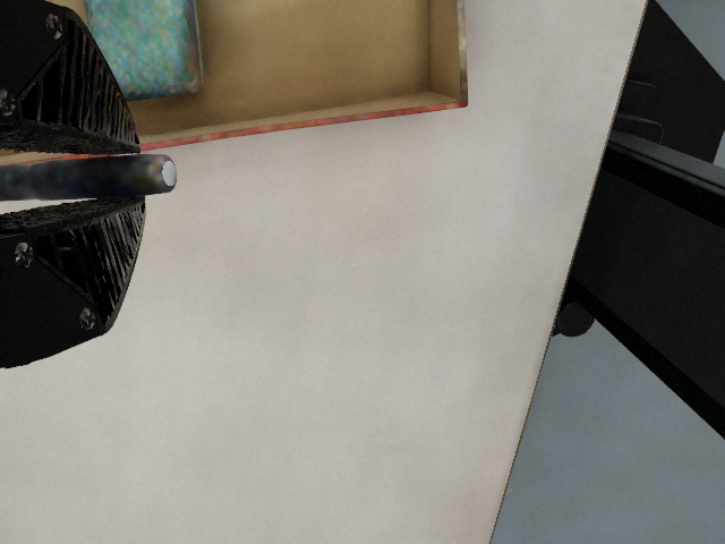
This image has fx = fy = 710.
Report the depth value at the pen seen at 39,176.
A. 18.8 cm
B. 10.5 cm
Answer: A
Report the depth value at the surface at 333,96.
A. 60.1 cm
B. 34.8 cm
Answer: B
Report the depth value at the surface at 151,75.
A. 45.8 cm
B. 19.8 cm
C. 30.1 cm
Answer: C
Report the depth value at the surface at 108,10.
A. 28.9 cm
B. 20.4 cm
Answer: A
